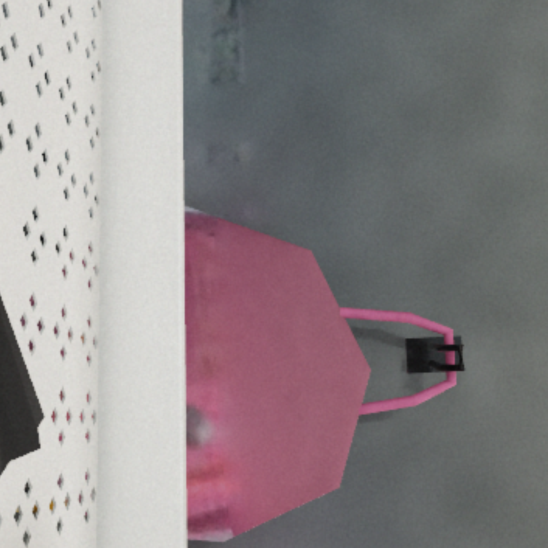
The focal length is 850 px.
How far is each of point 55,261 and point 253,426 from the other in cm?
34.4

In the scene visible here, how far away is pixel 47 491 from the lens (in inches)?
10.86

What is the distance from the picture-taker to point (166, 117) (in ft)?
1.153

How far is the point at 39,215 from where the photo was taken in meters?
0.278

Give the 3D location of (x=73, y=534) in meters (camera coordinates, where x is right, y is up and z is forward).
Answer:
(-0.068, -0.089, 0.298)

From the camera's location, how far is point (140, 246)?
342mm

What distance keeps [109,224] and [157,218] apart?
19 millimetres

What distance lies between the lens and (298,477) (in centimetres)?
61.0

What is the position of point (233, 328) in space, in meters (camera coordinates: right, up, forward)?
(-0.029, -0.039, 0.617)

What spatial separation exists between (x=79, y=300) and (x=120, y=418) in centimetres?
4.9

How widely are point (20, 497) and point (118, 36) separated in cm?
19.4

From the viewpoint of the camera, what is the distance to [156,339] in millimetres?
336

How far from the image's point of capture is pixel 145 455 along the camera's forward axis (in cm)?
32.8

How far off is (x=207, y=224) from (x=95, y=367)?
1.036 feet

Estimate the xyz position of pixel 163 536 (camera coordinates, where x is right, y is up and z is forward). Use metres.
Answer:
(-0.041, -0.097, 0.323)

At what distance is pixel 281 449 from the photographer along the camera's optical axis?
0.609 metres

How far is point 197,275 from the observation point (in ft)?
2.054
